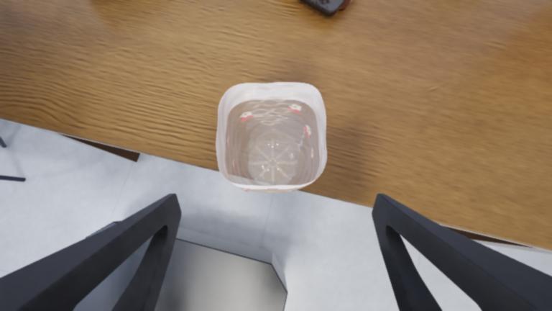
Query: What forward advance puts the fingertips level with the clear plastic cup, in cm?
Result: 12
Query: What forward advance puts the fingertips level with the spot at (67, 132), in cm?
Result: 13
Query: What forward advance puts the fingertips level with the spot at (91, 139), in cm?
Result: 12
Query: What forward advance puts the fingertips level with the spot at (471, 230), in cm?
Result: 6
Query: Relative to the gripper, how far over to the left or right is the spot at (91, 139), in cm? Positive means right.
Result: -19
